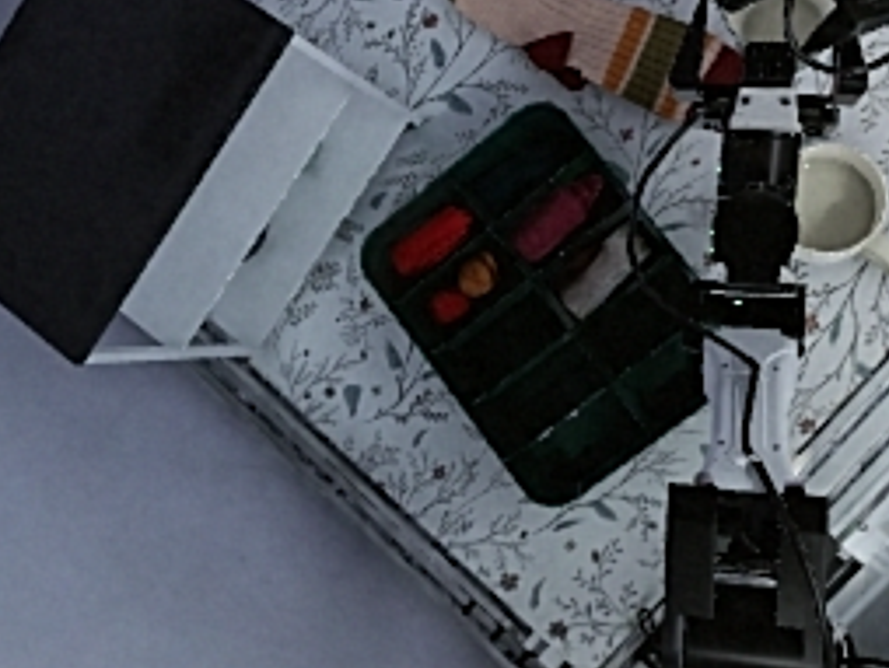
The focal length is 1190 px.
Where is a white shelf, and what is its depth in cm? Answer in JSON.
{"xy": [134, 110], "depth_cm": 87.0}
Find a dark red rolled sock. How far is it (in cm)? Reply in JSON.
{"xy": [530, 229], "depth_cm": 109.4}
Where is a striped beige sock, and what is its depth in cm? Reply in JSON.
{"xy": [596, 40], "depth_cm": 113.0}
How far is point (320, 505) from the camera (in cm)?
124.2
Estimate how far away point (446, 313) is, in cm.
111.8
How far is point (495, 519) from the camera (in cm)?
115.7
